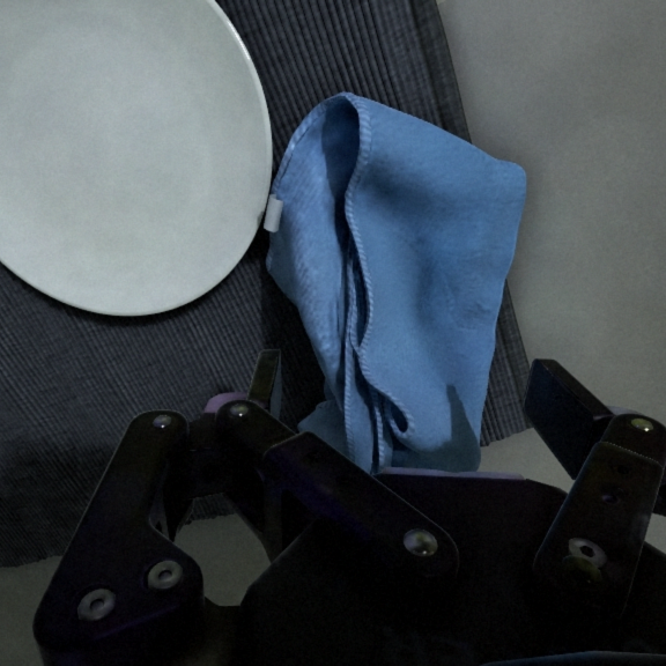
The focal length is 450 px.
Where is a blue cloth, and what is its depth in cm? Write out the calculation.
Location: (394, 290)
Endpoints: (267, 267), (500, 307)
Span in the image = √((500 - 267)² + (307 - 267)²) = 236 px
Real span ≈ 10.1 cm
Distance from the camera = focal length · real span / span in the image = 450 · 10.1 / 236 = 19.3 cm
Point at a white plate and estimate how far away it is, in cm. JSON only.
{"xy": [86, 208], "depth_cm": 19.2}
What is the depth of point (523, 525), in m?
0.083
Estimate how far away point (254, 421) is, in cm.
10.9
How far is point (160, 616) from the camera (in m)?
0.065
